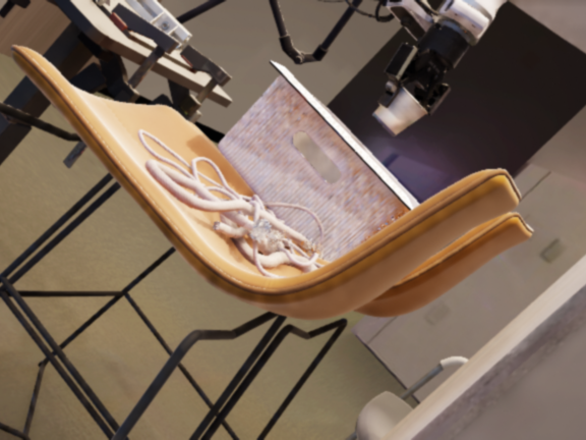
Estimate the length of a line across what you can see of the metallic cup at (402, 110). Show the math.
True span ≈ 6.8 cm
Endpoints: (384, 127), (415, 99)
Span in the image = sqrt((415 - 384)^2 + (127 - 99)^2) = 42 px
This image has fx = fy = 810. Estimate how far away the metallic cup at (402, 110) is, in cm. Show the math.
Depth = focal length * true span / span in the image = 810 * 6.8 / 42 = 131.1 cm
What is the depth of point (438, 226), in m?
0.794
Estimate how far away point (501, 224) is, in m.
1.154
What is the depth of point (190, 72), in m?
1.524
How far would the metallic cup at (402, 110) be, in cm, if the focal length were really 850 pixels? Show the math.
Depth = focal length * true span / span in the image = 850 * 6.8 / 42 = 137.6 cm
